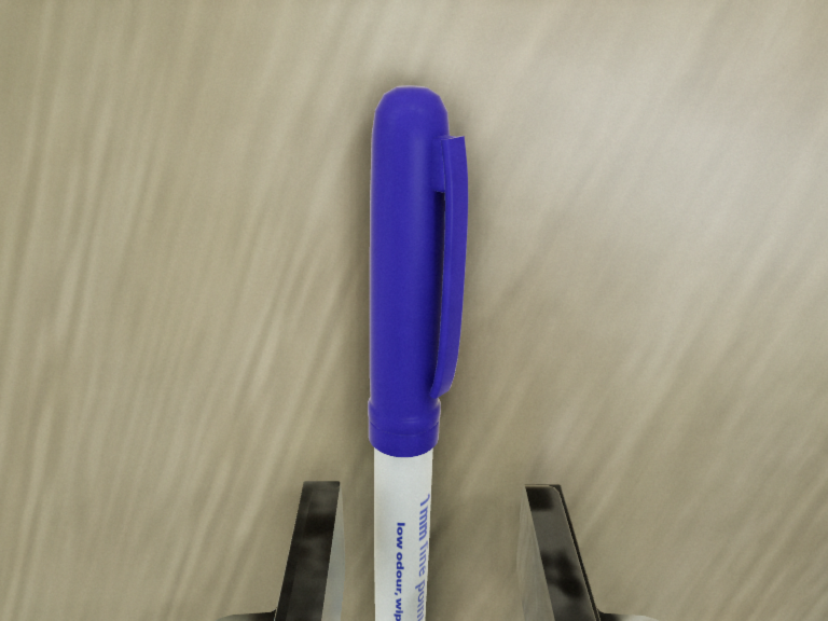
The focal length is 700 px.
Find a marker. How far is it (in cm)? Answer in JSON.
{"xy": [395, 592], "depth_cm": 14.0}
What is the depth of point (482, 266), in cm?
12.5
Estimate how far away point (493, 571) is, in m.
0.153
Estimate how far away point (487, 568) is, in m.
0.152
